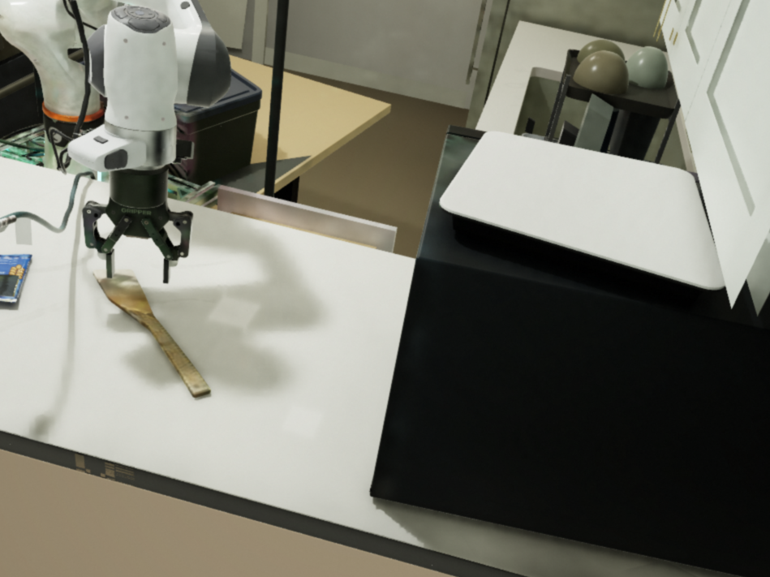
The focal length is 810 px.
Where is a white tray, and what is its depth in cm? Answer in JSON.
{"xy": [539, 182], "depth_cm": 85.6}
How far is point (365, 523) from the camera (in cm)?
90.8
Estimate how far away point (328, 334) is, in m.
1.192
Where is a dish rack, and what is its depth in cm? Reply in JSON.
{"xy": [664, 99], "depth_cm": 163.1}
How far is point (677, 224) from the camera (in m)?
0.821
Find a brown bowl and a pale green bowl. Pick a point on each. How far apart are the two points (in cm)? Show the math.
Brown bowl: pixel (614, 75), depth ~ 159.0 cm
Pale green bowl: pixel (642, 66), depth ~ 166.4 cm
Difference in the image plane ~ 8.8 cm
Depth difference = 166.4 - 159.0 = 7.4 cm
Distance = sqrt(difference in the image plane**2 + depth difference**2) = sqrt(8.8**2 + 7.4**2) = 11.5 cm
